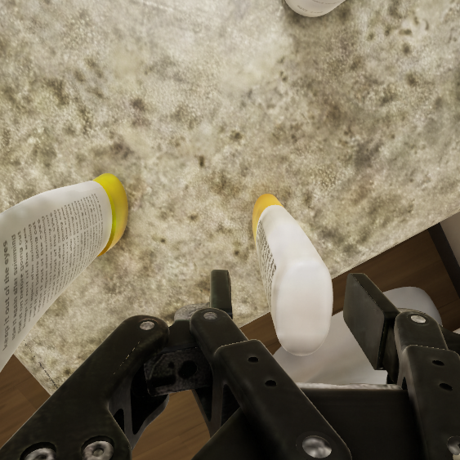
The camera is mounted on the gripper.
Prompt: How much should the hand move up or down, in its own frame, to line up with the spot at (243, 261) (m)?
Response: Move the gripper 0.025 meters down.

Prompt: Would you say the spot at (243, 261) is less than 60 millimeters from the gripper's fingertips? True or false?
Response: false

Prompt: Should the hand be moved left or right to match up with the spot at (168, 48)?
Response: Left.

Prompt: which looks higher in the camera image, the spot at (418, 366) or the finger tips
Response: In the camera image, the finger tips appear higher than the spot at (418, 366).

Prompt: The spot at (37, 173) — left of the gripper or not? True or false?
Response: true

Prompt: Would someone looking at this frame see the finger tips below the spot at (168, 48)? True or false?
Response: True.

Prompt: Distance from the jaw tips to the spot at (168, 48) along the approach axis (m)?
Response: Looks like 0.094 meters.

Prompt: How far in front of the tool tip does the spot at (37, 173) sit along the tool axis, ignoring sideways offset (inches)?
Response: Approx. 3.8 inches.

